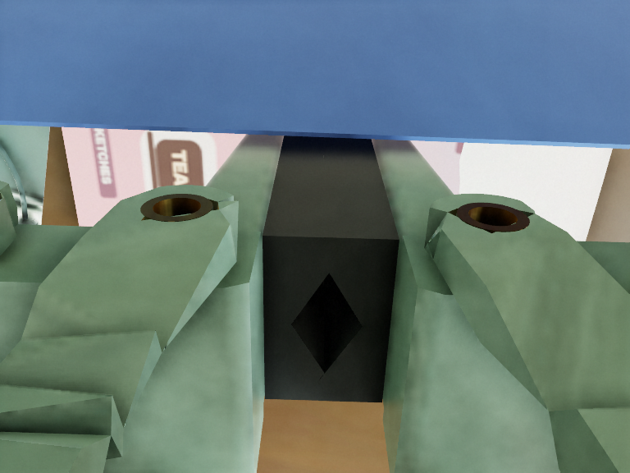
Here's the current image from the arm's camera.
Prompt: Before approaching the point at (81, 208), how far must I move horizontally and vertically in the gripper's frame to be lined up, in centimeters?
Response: 10.1 centimeters to the left, then 5.7 centimeters down.

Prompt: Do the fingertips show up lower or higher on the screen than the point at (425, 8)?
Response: Lower.

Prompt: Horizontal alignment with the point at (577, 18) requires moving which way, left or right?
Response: Right.

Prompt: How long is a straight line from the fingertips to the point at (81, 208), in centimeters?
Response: 16.5 centimeters.

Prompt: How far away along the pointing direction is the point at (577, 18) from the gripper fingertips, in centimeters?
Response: 0.7 centimeters.

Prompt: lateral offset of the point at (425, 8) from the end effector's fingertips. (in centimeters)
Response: 1.7 centimeters to the right.

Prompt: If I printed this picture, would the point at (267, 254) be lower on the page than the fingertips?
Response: Yes.

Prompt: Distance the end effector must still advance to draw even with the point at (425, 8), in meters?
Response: 0.008 meters.

